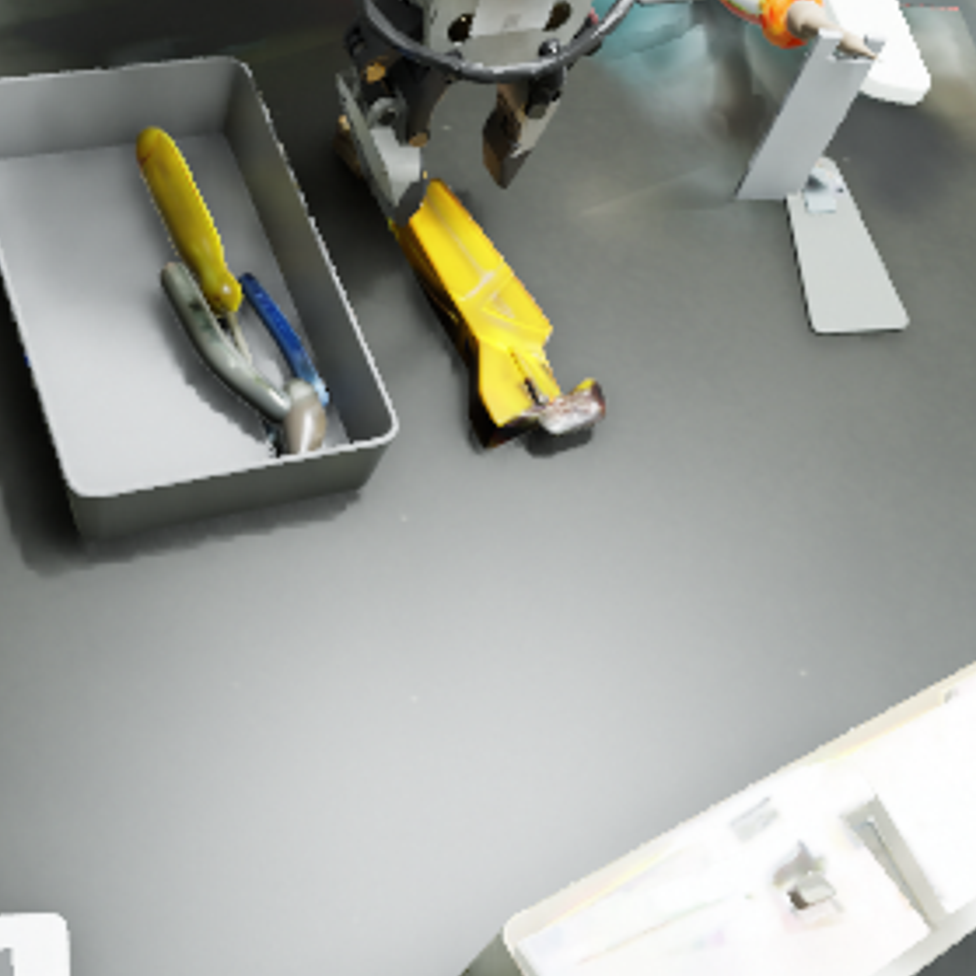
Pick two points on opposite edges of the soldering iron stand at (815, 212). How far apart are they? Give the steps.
Actual size ≈ 11.5 cm
Endpoints: (797, 74), (832, 335)
Size in the image = sqrt((832 - 797)^2 + (335 - 74)^2) = 263 px
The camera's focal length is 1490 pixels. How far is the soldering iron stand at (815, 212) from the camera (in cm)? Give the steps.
Distance from the camera = focal length * actual size / size in the image = 1490 * 11.5 / 263 = 65.2 cm
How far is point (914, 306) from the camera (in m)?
0.710
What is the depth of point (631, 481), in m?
0.634
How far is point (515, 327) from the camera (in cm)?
63.7
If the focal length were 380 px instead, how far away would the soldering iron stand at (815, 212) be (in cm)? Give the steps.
Distance from the camera = focal length * actual size / size in the image = 380 * 11.5 / 263 = 16.6 cm
